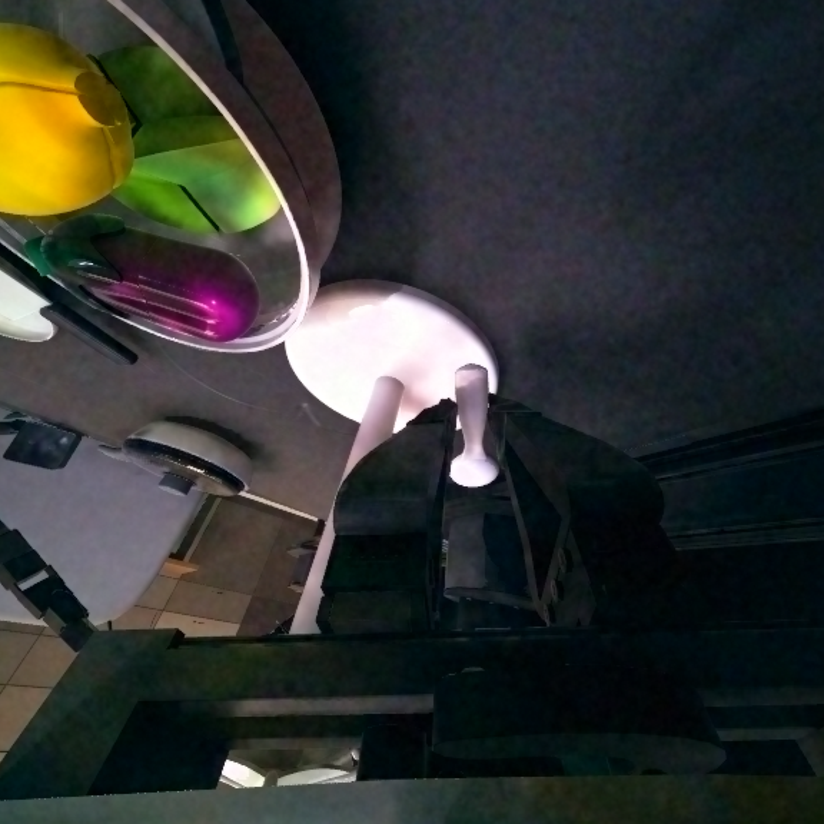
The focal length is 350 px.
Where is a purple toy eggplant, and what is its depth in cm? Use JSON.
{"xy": [178, 279], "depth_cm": 12.3}
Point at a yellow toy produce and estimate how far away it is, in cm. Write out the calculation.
Location: (40, 150)
Edge pixels: (15, 24), (15, 214)
Size in the image = 214 - 24 = 190 px
Actual size ≈ 4.4 cm
Depth = focal length * actual size / size in the image = 350 * 4.4 / 190 = 8.1 cm
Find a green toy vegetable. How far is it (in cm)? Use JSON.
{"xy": [192, 218], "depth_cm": 13.2}
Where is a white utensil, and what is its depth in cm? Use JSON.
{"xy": [475, 392], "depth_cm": 13.7}
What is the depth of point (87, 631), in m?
0.554
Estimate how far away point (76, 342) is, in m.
0.273
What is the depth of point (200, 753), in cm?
6.8
